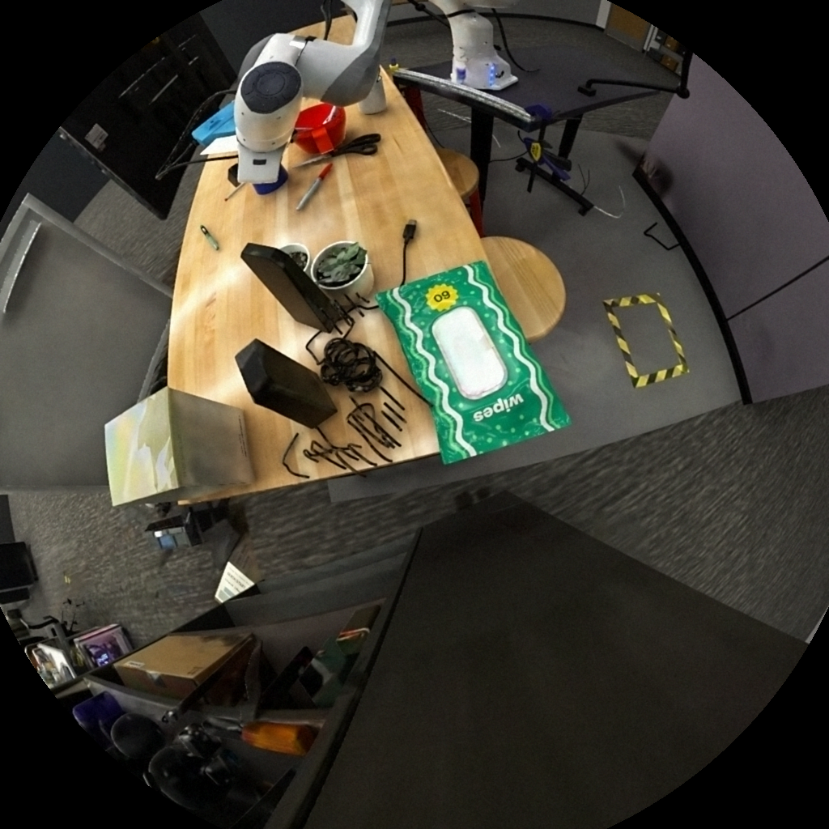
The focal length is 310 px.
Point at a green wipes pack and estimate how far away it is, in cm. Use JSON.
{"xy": [512, 388], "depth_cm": 34.2}
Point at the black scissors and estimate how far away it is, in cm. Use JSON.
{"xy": [347, 149], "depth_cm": 47.9}
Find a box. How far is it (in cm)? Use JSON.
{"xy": [155, 440], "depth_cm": 26.7}
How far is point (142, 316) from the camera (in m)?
1.138
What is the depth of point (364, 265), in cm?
37.9
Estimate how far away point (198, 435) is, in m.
0.312
